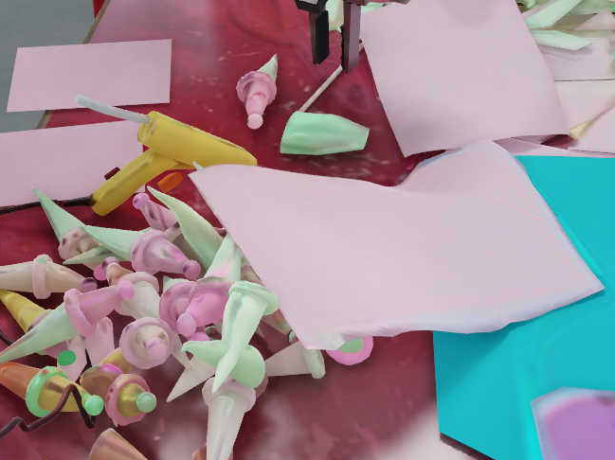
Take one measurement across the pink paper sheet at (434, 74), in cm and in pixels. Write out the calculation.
Real size ~ 15.3 cm
Edges: (375, 83), (543, 59)
Size in the image = sqrt((543 - 375)**2 + (83 - 59)**2) = 170 px
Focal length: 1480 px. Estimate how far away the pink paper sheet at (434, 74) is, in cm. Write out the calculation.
Depth = focal length * real size / size in the image = 1480 * 15.3 / 170 = 133.2 cm
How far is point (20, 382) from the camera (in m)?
1.064
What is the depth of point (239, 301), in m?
0.993
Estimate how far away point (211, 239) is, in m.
1.098
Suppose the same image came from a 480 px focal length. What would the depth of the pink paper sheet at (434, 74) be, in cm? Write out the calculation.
Depth = focal length * real size / size in the image = 480 * 15.3 / 170 = 43.2 cm
